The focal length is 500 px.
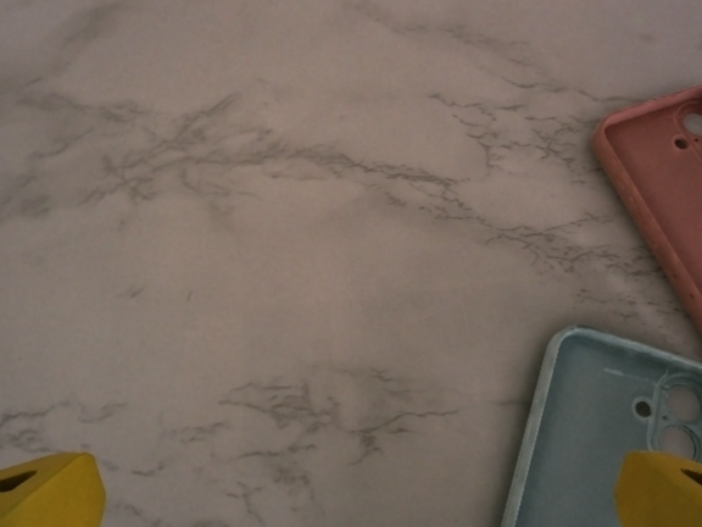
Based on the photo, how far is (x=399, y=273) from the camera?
23.4 cm

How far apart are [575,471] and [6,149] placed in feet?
1.026

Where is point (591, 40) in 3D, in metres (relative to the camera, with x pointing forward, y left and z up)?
(0.279, -0.135, 0.125)

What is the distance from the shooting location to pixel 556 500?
194mm

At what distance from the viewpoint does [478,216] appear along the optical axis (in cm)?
24.3

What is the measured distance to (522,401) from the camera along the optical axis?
0.692 ft

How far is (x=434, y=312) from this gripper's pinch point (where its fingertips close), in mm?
139

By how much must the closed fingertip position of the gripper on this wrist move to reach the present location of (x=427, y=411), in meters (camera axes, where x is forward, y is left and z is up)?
(0.118, -0.030, -0.024)

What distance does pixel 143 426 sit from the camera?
0.215 metres

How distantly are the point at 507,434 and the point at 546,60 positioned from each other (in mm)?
200

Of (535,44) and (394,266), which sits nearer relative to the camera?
(394,266)

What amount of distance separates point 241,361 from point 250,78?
0.511 feet

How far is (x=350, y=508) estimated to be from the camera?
0.200m

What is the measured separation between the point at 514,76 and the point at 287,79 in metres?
0.125

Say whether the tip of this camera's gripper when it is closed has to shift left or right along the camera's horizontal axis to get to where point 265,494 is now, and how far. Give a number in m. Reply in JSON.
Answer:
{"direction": "left", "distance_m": 0.037}

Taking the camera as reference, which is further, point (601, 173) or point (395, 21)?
point (395, 21)

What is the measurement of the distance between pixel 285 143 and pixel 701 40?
238 millimetres

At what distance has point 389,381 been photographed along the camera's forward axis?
8.53 inches

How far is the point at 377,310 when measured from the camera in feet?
0.749

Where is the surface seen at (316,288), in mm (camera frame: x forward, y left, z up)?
(233, 16, -12)

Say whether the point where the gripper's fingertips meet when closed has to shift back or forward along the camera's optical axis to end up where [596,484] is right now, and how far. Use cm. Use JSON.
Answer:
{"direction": "forward", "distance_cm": 10.2}

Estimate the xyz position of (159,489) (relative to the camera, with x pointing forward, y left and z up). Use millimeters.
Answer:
(205, 77, -91)

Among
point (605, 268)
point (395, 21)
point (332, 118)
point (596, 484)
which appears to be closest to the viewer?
point (596, 484)

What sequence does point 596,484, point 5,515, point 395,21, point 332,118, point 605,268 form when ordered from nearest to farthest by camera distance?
point 5,515, point 596,484, point 605,268, point 332,118, point 395,21

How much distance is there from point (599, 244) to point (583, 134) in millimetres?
62

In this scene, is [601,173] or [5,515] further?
[601,173]

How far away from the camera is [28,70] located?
0.945 ft
